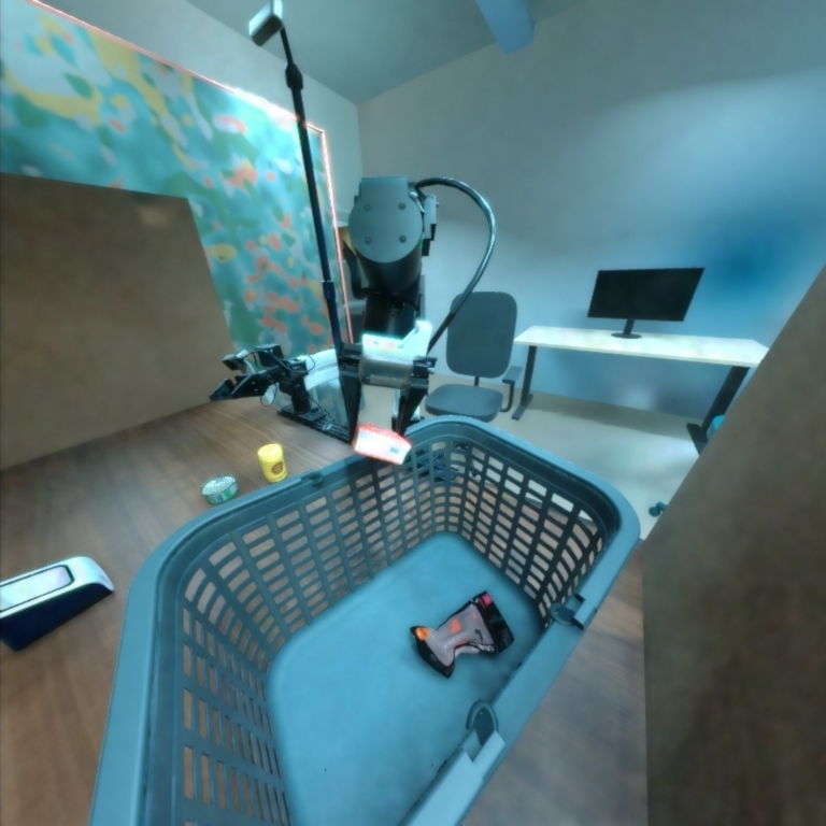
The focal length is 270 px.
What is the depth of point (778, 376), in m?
0.31
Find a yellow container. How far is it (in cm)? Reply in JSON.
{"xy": [274, 466], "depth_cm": 72.8}
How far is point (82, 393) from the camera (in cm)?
94.0
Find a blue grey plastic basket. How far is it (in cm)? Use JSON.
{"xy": [350, 702], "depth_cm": 34.3}
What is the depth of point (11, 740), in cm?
34.2
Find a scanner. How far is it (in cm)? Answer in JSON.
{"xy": [22, 603], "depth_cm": 41.1}
